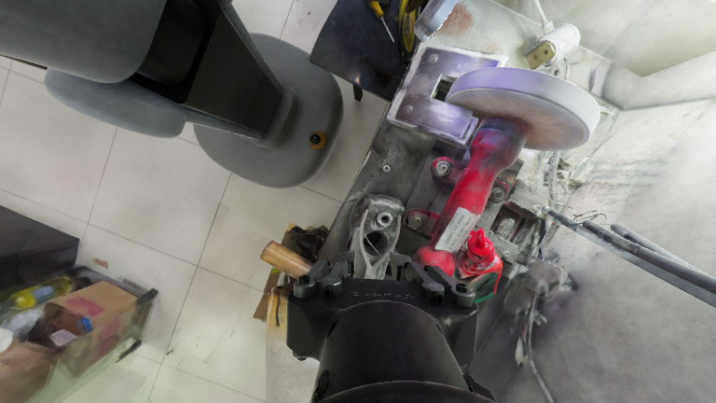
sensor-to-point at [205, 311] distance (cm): 127
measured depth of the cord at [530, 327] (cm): 28
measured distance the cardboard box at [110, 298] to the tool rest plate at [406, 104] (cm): 154
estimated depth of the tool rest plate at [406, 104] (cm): 29
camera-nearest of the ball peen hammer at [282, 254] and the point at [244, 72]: ball peen hammer at [282, 254]
